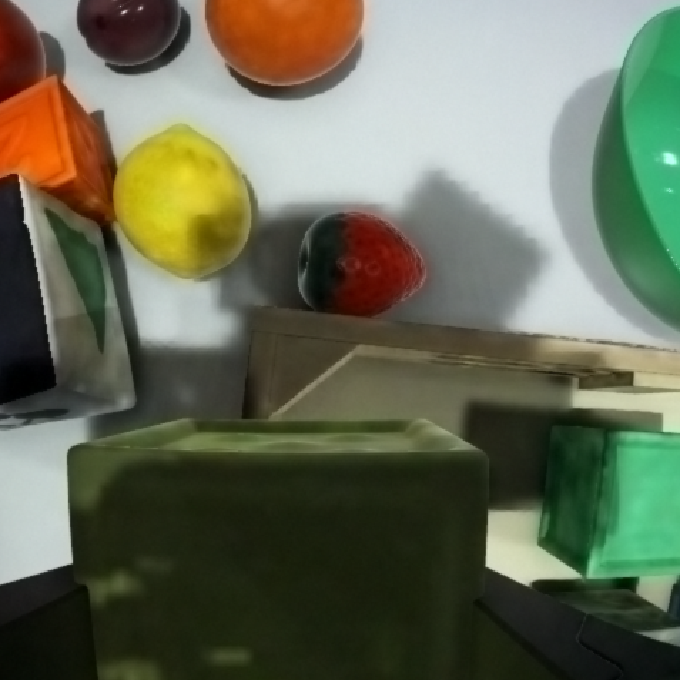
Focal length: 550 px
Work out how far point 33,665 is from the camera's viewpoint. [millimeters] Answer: Approximately 50 millimeters.
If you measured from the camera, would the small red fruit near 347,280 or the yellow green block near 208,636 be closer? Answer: It looks like the yellow green block is nearer.
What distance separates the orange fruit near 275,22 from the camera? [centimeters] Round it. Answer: It's 19 centimeters away.
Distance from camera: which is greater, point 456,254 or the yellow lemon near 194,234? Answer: Point 456,254 sits farther back.
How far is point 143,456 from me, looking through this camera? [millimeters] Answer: About 65 millimeters from the camera.
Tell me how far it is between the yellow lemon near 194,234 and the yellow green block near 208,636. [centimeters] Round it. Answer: 15 centimeters
